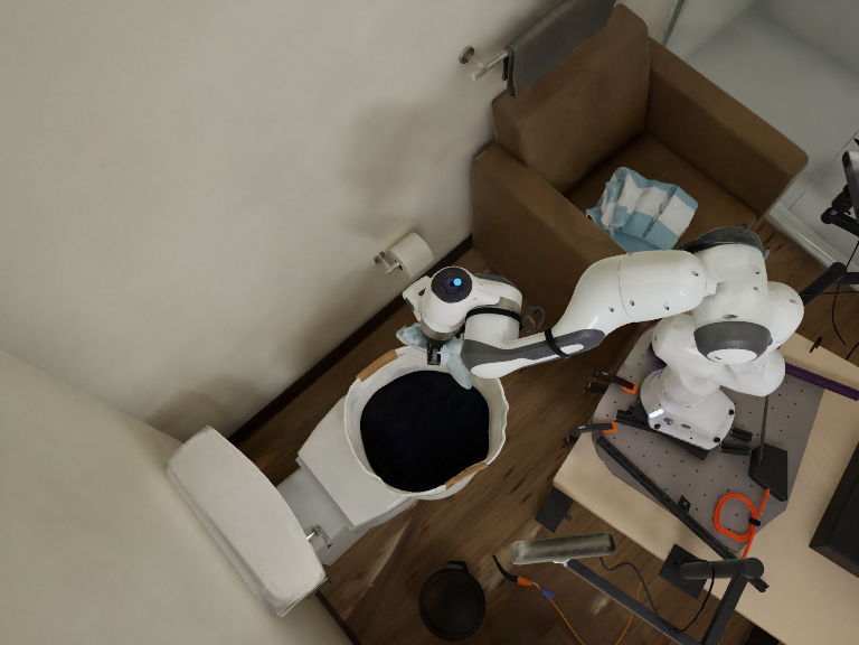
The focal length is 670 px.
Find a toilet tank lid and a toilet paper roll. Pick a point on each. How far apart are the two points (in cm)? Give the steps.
Toilet tank lid: pixel (294, 564), depth ≈ 157.3 cm
Toilet paper roll: pixel (413, 248), depth ≈ 217.2 cm
Offset in the image plane ≈ 85.5 cm
Depth offset = 217.2 − 157.3 = 59.9 cm
Straight-line distance = √(offset in the image plane² + depth offset²) = √(85.5² + 59.9²) = 104.4 cm
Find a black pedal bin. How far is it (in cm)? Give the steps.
Pixel: (446, 610)
Edges: (432, 574), (471, 634)
Span in pixels = √((471 − 432)² + (634 − 574)²) = 72 px
Physical span ≈ 20.3 cm
Depth = focal length × physical span / span in pixels = 670 × 20.3 / 72 = 188.9 cm
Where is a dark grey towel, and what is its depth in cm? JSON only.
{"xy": [541, 40], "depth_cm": 176.7}
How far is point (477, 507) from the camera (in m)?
2.39
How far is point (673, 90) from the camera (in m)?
2.18
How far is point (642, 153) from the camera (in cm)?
236.2
